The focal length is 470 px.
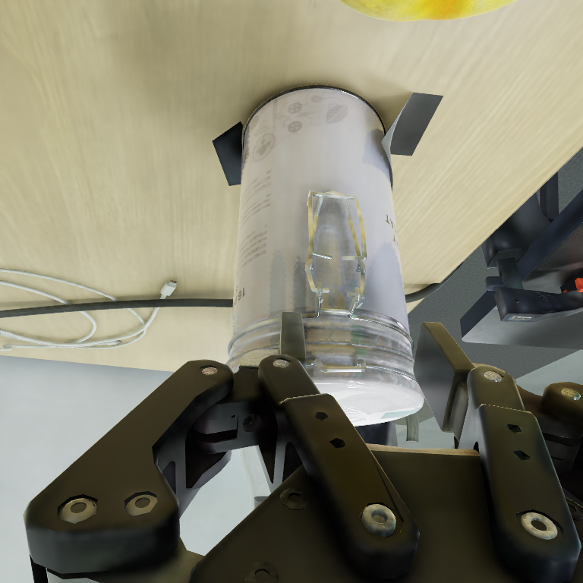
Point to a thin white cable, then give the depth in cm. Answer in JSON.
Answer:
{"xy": [103, 348], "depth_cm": 64.6}

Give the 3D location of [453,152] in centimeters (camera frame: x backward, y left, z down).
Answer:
(-30.3, -10.5, -9.0)

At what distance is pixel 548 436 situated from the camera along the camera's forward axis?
124 millimetres

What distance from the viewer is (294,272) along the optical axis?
8.04 inches

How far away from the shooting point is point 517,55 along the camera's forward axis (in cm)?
24.1

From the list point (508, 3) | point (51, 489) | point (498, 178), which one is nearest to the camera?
point (51, 489)

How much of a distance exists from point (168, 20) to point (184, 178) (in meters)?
0.117

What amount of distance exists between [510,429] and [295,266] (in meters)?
0.122

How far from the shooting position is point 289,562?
71 mm

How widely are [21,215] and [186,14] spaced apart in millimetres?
239

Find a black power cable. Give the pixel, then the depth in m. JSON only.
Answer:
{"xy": [143, 304], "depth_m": 0.498}

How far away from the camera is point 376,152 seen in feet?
0.833

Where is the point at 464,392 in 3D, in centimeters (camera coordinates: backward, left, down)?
(-13.1, -4.9, 2.8)

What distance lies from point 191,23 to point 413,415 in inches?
37.36

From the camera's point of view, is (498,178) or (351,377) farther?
(498,178)

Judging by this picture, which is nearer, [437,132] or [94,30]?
[94,30]

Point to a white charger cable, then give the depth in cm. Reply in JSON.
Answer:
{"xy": [76, 344], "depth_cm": 62.3}

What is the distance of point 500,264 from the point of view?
44.0cm

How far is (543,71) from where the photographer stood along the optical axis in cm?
24.9

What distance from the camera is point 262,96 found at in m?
0.269
